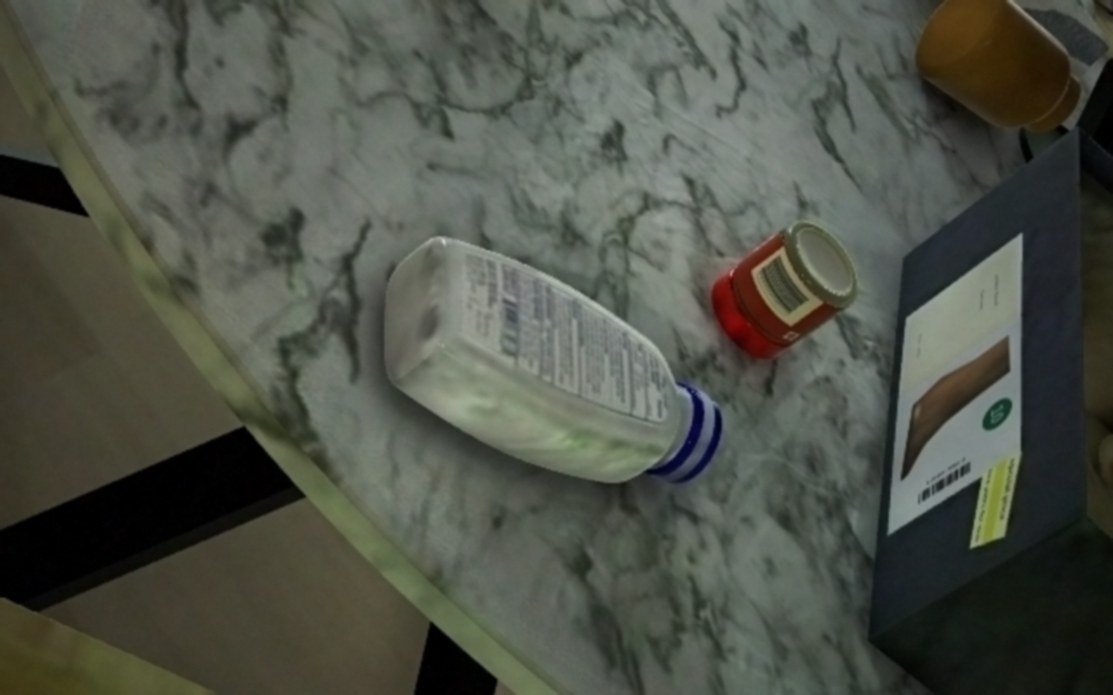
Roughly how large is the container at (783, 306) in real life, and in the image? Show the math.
Real span ≈ 5.5 cm
Edge pixels: (746, 317), (843, 248)
Span in pixels = √((843 - 746)² + (317 - 248)²) = 119 px
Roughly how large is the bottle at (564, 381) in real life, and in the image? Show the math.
Real span ≈ 12.9 cm
Edge pixels: (386, 293), (685, 442)
Span in pixels = √((685 - 386)² + (442 - 293)²) = 334 px
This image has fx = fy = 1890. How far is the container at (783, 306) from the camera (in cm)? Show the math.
Depth = focal length × real span / span in pixels = 1890 × 5.5 / 119 = 87.4 cm
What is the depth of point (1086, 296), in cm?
98.2
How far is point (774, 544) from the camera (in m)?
0.782
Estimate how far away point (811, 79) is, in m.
1.024
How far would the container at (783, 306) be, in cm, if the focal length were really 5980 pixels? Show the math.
Depth = focal length × real span / span in pixels = 5980 × 5.5 / 119 = 276.4 cm
